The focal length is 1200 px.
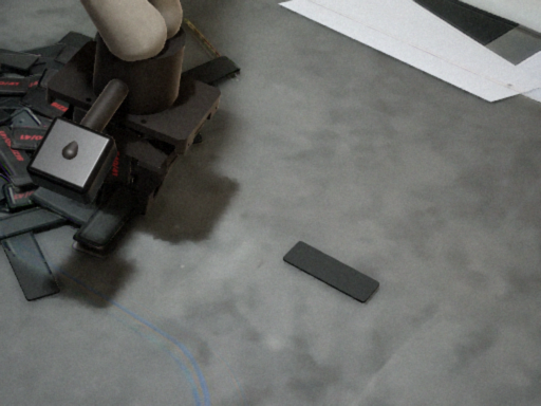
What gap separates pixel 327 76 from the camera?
100.9 centimetres

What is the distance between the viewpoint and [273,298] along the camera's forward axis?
81.9 centimetres

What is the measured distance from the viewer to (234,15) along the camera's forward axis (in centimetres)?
106.4

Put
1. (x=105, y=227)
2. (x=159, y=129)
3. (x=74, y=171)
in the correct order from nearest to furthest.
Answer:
1. (x=74, y=171)
2. (x=159, y=129)
3. (x=105, y=227)

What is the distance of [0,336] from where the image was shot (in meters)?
0.776

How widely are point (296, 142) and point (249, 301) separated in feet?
0.575

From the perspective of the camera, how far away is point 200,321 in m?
0.799

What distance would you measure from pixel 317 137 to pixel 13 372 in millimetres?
320

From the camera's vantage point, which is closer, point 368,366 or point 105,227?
point 368,366

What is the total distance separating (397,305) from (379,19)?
1.134 feet

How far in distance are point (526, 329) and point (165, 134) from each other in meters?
0.279

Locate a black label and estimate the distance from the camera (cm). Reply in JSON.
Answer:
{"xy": [112, 215], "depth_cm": 85.6}

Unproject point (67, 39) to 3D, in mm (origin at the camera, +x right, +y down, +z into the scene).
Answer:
(-172, -138, 1013)

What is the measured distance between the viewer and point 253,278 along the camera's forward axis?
0.831 metres

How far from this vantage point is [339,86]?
1.000 meters

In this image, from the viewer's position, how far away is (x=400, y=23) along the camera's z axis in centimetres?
107.4

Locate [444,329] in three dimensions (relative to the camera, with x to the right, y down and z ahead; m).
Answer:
(0.118, 0.086, 0.810)

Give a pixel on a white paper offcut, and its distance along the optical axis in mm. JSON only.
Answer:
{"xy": [436, 55], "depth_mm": 1042}

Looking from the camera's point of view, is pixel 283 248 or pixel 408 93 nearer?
pixel 283 248
